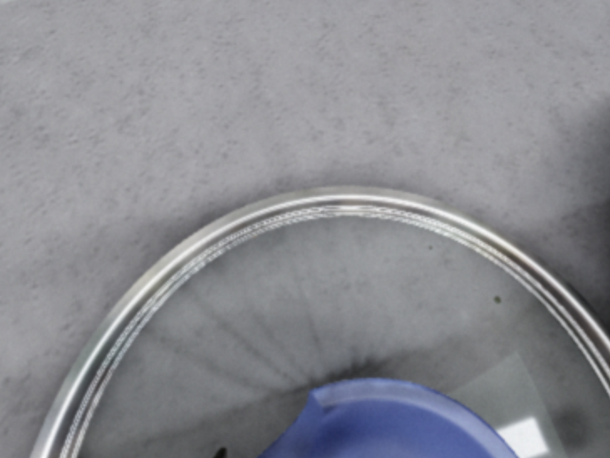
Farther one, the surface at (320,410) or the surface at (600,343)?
the surface at (600,343)
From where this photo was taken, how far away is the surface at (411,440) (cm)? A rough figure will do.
8 cm
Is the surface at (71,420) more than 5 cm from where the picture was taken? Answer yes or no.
yes
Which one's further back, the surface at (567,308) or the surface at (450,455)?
the surface at (567,308)
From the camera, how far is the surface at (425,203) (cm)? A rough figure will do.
12 cm
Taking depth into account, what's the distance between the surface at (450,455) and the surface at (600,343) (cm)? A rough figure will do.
7 cm
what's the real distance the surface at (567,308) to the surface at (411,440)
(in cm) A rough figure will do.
8 cm
